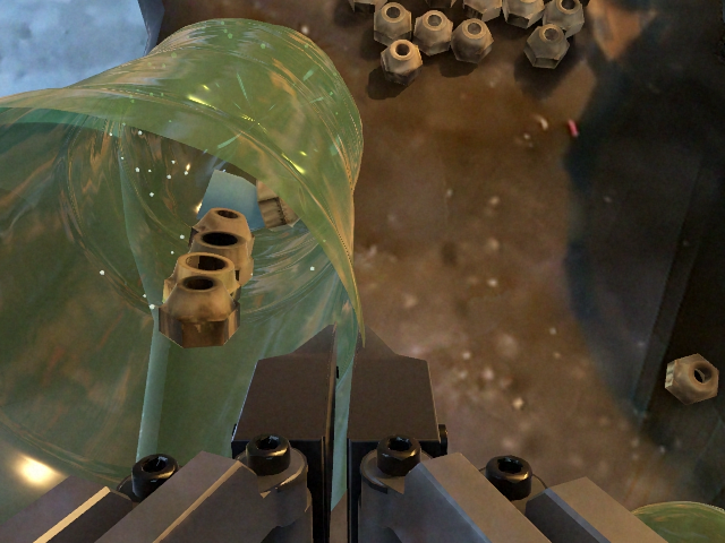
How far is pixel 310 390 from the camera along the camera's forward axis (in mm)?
108

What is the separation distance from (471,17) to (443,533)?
370mm

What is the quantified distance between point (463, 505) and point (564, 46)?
356 mm

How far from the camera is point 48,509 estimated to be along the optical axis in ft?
0.22

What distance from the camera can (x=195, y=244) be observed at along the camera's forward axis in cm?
28.1

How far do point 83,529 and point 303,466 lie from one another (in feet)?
0.09

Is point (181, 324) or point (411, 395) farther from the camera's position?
point (181, 324)

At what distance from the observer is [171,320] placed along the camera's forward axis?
0.24 metres

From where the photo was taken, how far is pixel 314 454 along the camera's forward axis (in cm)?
9.5

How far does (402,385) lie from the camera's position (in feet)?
0.36

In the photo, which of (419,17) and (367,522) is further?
(419,17)

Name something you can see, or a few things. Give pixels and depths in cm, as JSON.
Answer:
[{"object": "small nut", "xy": [432, 42], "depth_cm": 38.0}, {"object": "brass nut", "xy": [202, 315], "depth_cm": 23.5}]

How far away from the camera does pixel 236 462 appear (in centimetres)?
7.5

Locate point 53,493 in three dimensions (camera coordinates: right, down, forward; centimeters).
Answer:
(-3.0, 2.2, 7.0)

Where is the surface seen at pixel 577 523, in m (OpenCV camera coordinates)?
(0.020, 0.024, 0.066)

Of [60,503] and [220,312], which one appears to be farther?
[220,312]

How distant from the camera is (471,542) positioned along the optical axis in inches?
2.59
